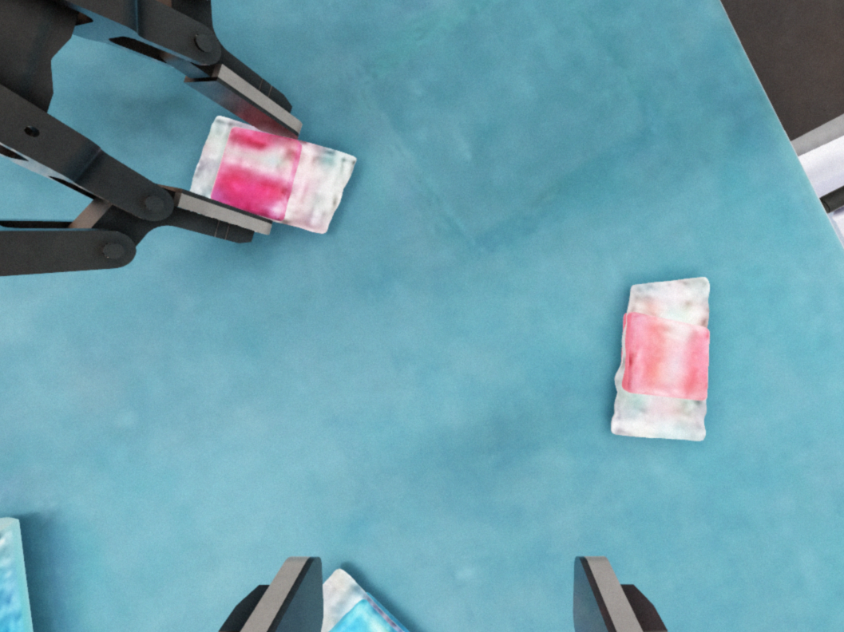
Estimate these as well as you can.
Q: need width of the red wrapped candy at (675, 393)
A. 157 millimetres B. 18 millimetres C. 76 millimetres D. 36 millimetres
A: D
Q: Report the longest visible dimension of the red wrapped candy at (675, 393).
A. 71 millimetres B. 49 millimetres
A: A
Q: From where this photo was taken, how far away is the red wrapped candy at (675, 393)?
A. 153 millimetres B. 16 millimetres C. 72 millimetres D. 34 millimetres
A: A
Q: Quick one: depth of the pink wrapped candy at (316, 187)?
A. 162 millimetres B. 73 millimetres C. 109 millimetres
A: A
